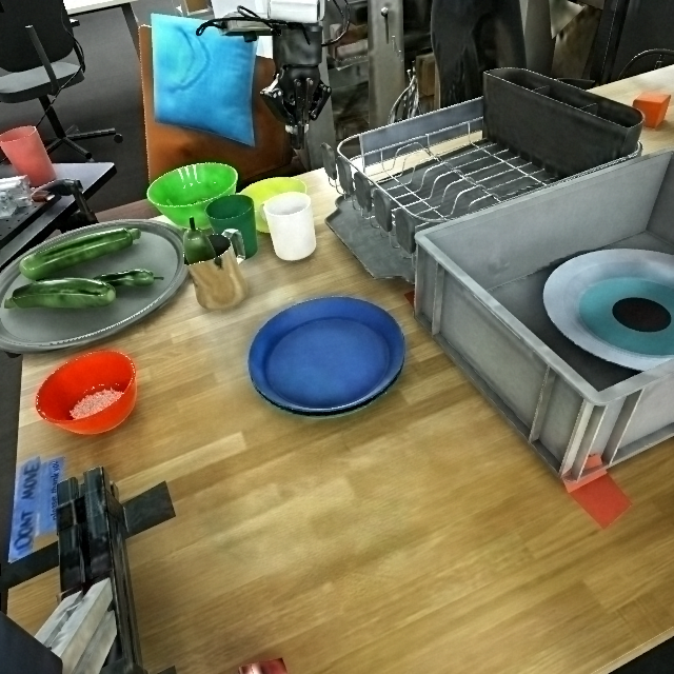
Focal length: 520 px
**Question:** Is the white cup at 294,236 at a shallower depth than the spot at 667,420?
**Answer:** no

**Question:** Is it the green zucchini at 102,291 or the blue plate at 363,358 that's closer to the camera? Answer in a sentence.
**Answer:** The blue plate is in front.

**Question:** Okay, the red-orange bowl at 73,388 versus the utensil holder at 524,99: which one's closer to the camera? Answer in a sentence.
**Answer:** It looks like the red-orange bowl is nearer.

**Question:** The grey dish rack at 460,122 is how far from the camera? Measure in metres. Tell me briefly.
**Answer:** Maybe 0.917 m.

